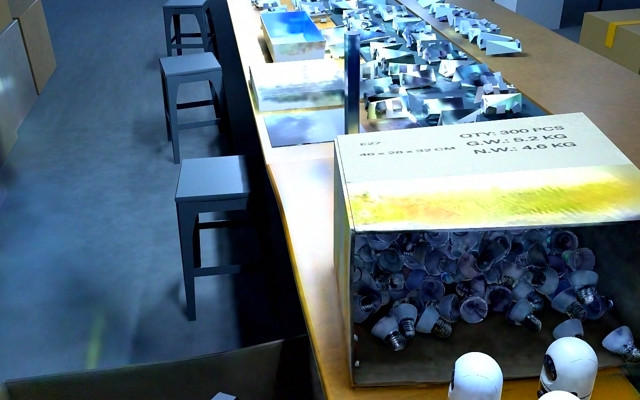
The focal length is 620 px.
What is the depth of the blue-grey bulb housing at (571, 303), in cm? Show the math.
True size ≈ 5.1 cm
Endpoints: (557, 295), (585, 311)
Size in the image = √((585 − 557)² + (311 − 295)²) = 32 px
Distance from the camera = focal length × true size / size in the image = 620 × 5.1 / 32 = 98.8 cm
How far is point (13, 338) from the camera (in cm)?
205.0
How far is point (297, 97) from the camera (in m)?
1.893
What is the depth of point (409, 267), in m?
1.114
